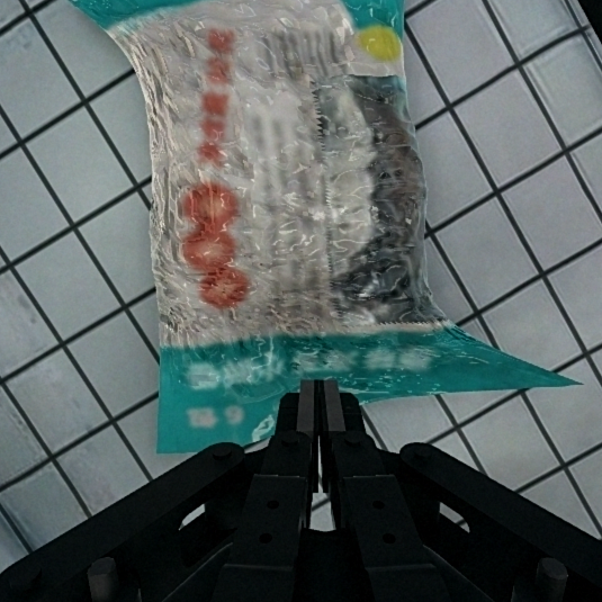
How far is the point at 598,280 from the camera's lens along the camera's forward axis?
22.0 cm

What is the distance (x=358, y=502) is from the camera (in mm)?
93

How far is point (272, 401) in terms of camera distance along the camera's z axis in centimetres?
20.4

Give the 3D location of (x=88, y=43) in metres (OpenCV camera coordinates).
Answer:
(-0.102, -0.124, 0.215)

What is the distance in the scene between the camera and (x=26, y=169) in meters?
0.221

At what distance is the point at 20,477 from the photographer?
9.19 inches

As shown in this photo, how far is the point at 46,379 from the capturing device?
0.755ft

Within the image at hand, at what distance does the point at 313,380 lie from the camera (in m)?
0.162

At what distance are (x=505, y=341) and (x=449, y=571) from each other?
162 mm

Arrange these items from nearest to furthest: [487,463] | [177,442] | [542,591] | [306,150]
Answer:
[542,591]
[306,150]
[177,442]
[487,463]

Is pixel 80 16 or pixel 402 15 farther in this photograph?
pixel 80 16

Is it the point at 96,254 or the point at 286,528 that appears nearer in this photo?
the point at 286,528

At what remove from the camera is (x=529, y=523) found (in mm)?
94

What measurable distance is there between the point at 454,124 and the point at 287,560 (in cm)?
20.6

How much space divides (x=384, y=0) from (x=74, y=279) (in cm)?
19.2

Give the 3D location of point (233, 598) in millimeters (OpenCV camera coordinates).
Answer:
(-11, 47, 70)

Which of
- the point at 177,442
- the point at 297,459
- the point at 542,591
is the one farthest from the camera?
the point at 177,442

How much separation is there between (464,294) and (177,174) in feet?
0.481

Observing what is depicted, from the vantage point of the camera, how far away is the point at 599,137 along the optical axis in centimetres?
21.5

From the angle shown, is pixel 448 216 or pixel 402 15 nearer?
pixel 402 15

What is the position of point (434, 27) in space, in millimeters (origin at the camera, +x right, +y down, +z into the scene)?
(64, -131, 211)

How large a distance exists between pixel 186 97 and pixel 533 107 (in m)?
0.164

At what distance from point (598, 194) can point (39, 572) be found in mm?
258
